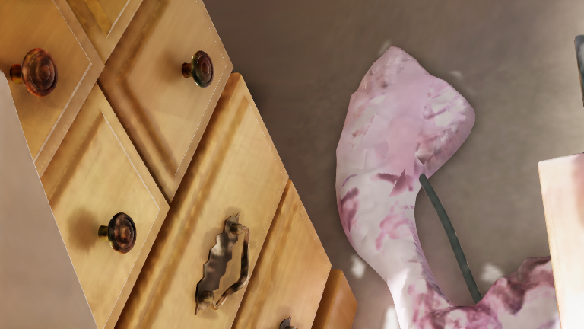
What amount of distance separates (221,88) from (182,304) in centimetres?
20.7

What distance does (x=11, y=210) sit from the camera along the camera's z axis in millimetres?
447

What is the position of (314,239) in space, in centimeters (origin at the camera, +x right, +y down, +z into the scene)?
(2.4, 8.0, 115.1)

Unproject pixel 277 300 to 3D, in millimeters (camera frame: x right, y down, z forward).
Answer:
(-14, 134, 1067)

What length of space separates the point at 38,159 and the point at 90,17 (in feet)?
0.40

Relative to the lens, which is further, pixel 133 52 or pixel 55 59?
pixel 133 52

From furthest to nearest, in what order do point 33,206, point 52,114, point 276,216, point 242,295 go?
point 276,216 → point 242,295 → point 52,114 → point 33,206

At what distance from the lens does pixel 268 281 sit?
1.05 metres

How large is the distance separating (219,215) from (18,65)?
31.4 cm

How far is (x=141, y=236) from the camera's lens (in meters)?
0.85

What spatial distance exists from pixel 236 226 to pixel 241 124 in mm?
99

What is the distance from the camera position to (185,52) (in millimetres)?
919

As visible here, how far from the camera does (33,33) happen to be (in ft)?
2.33

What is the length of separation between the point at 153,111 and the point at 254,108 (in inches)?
7.31

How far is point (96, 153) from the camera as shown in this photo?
796 mm

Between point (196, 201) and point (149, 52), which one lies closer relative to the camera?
point (149, 52)

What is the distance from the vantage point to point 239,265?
3.268 feet

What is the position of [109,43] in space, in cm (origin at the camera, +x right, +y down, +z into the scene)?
(-13.5, -9.0, 79.8)

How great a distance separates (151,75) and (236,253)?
0.21 metres

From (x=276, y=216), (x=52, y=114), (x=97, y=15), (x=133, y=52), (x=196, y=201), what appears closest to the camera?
(x=52, y=114)

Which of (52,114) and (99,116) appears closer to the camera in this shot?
(52,114)

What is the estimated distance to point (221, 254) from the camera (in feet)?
3.15

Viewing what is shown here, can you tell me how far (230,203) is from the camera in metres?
0.98
